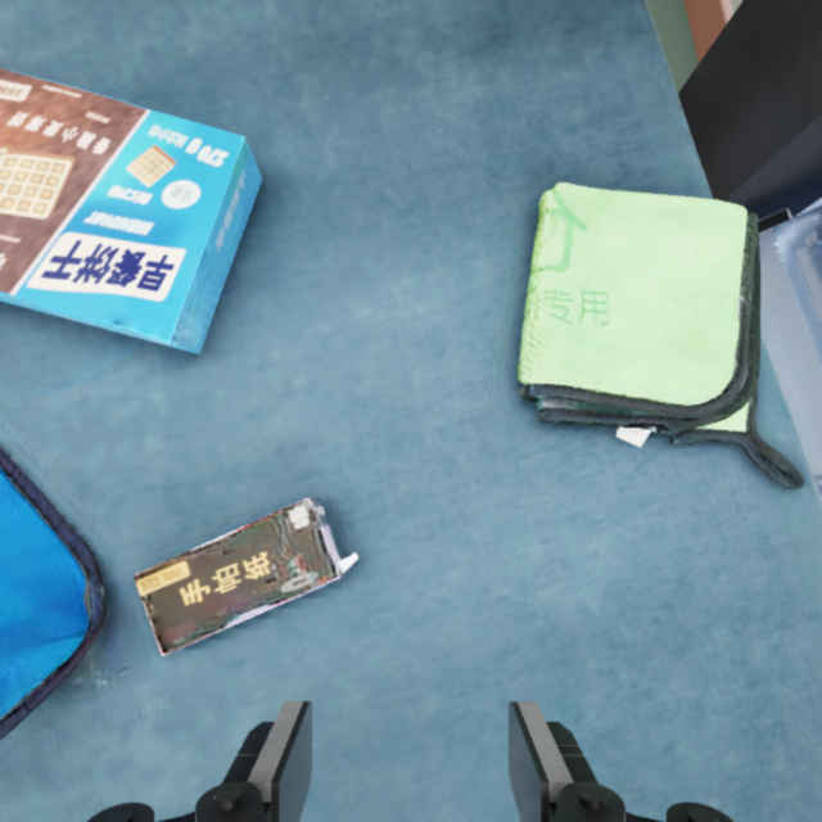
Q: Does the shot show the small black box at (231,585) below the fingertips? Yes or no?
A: no
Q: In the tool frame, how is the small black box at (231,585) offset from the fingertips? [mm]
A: left 101 mm, down 12 mm and forward 183 mm
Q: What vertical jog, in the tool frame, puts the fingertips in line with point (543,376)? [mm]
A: up 107 mm
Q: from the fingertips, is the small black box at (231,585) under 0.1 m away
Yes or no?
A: no
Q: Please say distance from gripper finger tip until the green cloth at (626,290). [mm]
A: 307 mm
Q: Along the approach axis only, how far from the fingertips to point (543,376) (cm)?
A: 20.9 cm
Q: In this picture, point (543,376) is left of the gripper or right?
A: right
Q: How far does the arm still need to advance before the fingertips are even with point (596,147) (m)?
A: 0.262 m
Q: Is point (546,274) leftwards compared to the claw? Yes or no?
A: no
